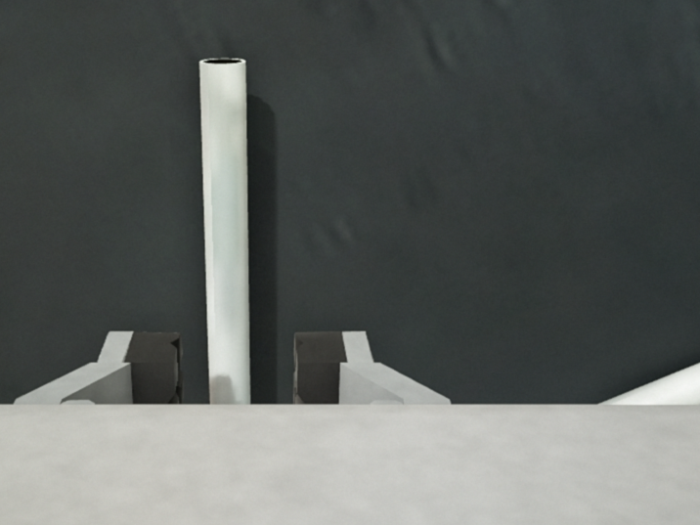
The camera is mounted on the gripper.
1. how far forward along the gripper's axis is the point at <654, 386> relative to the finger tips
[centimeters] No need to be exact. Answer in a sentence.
The gripper's remaining advance to be level with the point at <654, 386> is 3 centimeters.
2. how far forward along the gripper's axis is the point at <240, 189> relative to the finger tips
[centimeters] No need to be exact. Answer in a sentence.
The gripper's remaining advance to be level with the point at <240, 189> is 2 centimeters.
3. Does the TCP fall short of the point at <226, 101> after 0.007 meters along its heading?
Yes
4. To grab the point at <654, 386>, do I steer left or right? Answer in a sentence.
The side of the gripper that the point at <654, 386> is on is the right.
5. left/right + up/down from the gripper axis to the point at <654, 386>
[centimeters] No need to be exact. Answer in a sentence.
The in-plane displacement from the gripper axis to the point at <654, 386> amounts to 10 centimeters to the right and 2 centimeters down.
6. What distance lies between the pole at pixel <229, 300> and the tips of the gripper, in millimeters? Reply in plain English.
Straight-line range from the fingertips to the pole at pixel <229, 300>: 18 millimeters.
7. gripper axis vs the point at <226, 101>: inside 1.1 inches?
No
